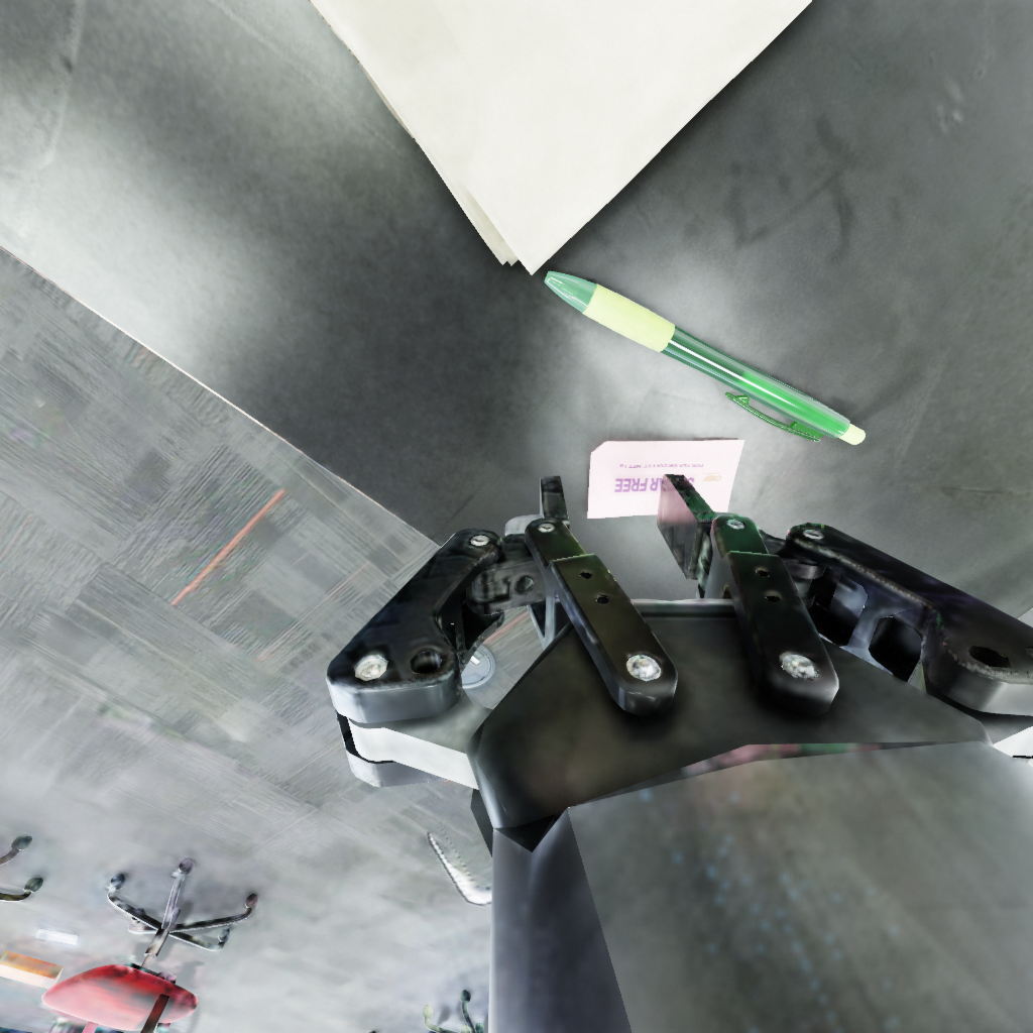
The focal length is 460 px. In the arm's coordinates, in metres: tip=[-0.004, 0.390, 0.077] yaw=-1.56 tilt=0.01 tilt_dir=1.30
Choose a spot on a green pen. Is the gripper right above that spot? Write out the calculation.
Green pen: at (732, 372)
Spot straight below the gripper: (599, 475)
Error right in the picture ≈ 0.044 m
Error up in the picture ≈ 0.043 m
Picture right, in the arm's axes = (cos(yaw), sin(yaw)) = (cos(-1.56), sin(-1.56)) = (0.011, -1.000)
Picture up, in the arm's axes = (-sin(yaw), cos(yaw)) = (1.000, 0.011)
Move = error right × picture right + error up × picture up = 0.044 × (0.011, -1.000) + 0.043 × (1.000, 0.011) = (0.043, -0.044) m
New position = tip + move = (-0.004, 0.390) + (0.043, -0.044) = (0.039, 0.346) m
Length of the move = √(0.043² + (-0.044)²) = 0.062 m
Lined up (within 0.02 m)? 0.062 ≥ 0.02, so no
